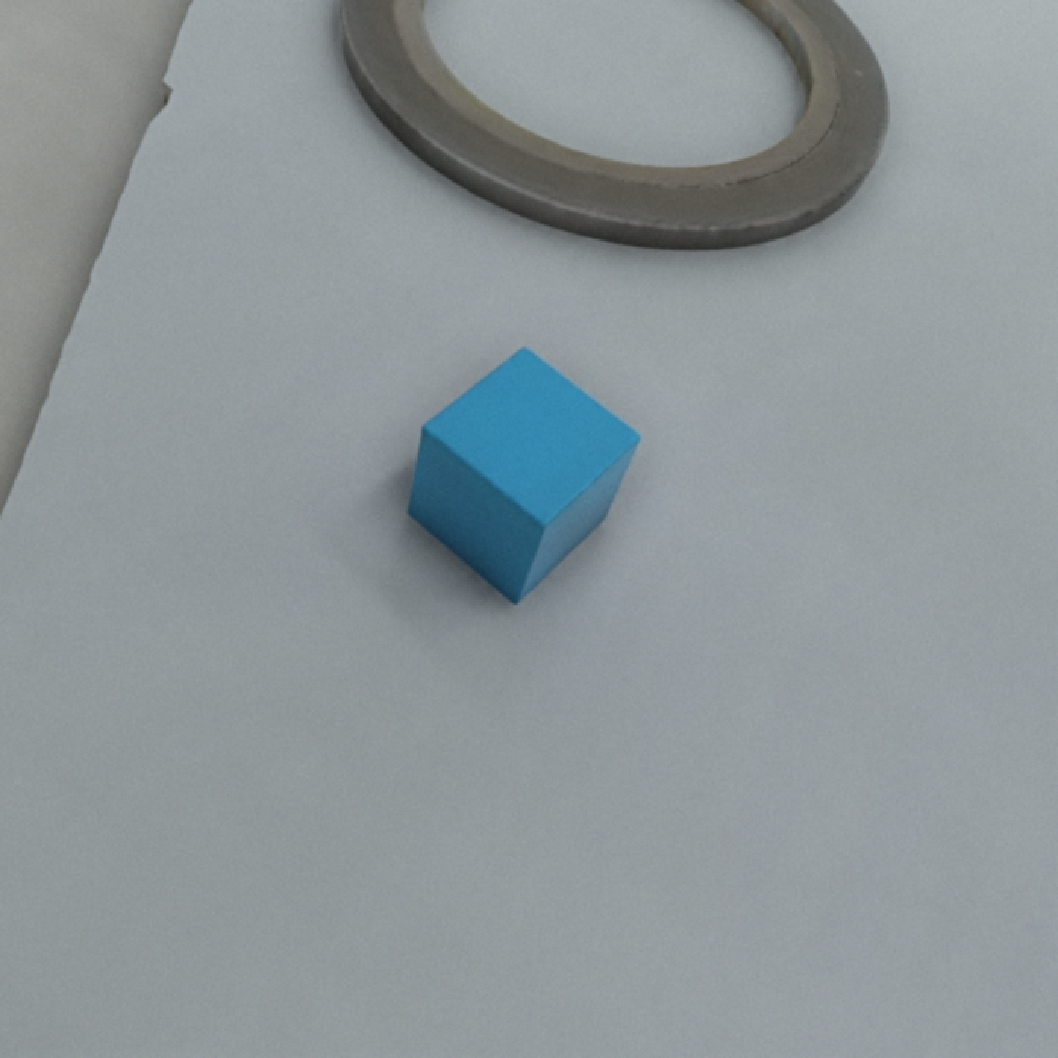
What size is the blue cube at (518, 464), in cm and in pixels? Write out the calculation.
True size ≈ 2.7 cm
Edge pixels: (448, 548), (582, 391)
Apparent size = √((582 − 448)² + (548 − 391)²) = 206 px
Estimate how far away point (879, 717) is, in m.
0.149
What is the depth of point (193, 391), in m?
0.160
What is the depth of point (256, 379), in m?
0.163
